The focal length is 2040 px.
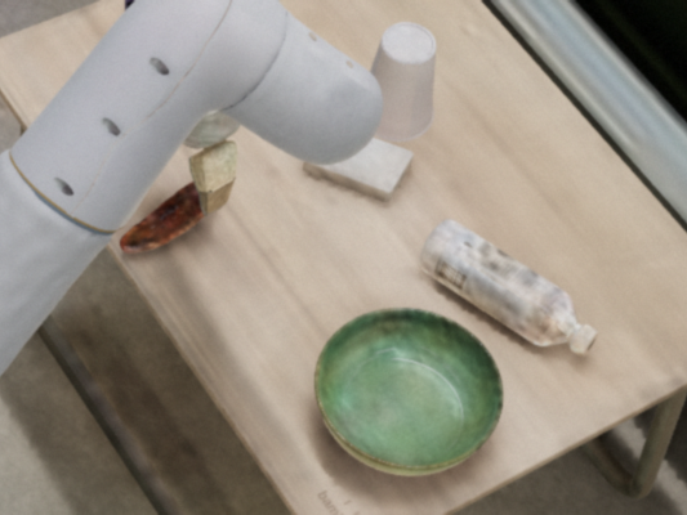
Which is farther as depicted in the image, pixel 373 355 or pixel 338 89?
pixel 373 355

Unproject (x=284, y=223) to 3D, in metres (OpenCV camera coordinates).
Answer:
(-0.068, -0.039, 2.330)

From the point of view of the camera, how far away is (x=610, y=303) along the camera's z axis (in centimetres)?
231.5

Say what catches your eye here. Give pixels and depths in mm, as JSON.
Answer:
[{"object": "cup", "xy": [413, 89], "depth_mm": 2362}, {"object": "green bowl", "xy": [378, 407], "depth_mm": 2183}, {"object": "dark red chili pepper", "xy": [141, 237], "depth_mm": 2268}, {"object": "bottle", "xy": [541, 310], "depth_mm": 2224}]

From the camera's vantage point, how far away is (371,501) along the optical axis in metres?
2.130

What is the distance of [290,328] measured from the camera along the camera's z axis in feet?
7.369

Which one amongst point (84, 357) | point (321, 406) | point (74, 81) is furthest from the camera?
point (84, 357)

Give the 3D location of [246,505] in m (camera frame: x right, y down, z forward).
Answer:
(-0.124, 0.319, 2.622)

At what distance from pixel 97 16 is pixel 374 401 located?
63.2cm

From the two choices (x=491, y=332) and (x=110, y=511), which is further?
(x=110, y=511)

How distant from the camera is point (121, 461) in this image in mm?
2640

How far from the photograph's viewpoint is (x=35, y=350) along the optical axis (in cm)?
272.4

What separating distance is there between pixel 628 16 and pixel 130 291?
2.521 ft

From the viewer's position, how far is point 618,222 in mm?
2386

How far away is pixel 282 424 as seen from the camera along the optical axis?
7.129 ft

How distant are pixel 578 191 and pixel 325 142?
749 mm

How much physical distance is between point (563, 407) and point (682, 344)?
0.170 metres

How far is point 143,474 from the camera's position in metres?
2.602
